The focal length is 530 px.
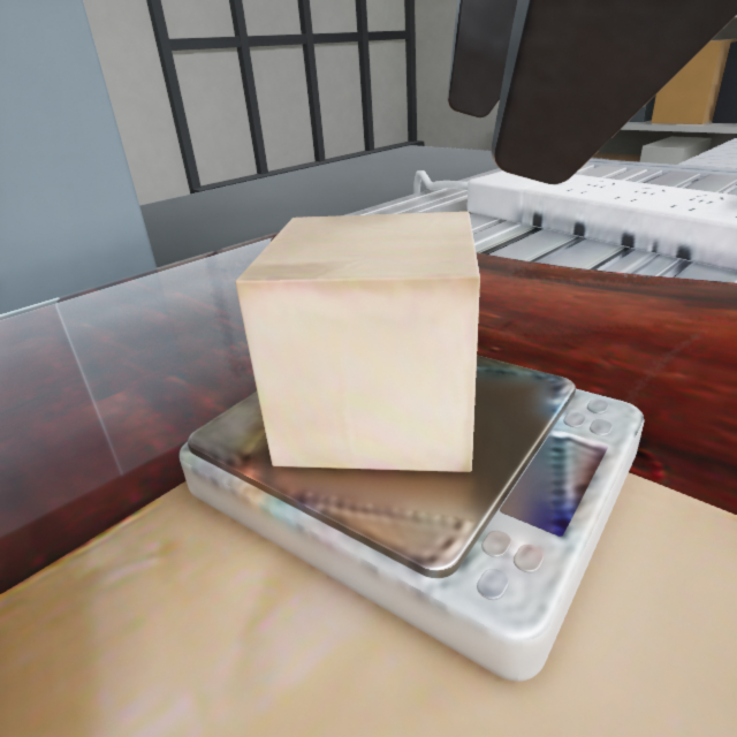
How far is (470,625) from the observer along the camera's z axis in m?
0.120

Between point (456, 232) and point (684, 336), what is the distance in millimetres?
165

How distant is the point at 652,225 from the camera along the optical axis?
36.7 centimetres

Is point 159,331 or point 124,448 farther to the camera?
point 159,331

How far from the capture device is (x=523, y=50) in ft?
0.207

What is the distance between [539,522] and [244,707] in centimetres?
8.4

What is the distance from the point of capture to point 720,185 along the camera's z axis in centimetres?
52.8

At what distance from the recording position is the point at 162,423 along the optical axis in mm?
232

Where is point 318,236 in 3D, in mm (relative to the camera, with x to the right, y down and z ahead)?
(-15, -39, 159)

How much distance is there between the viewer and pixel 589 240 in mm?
410

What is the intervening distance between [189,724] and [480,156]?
1.152 meters

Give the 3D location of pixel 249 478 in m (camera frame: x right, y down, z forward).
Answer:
(-0.036, 0.033, 0.159)

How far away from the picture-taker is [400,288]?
0.127 metres

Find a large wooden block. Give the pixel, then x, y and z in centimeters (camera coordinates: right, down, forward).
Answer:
[369,348], at (0.0, -0.5, 13.6)

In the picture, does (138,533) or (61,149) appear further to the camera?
(61,149)

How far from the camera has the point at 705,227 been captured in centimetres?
34.1

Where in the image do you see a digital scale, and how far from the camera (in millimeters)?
(553, 451), 164 millimeters

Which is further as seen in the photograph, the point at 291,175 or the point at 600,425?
the point at 291,175

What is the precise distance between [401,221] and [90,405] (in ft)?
0.568
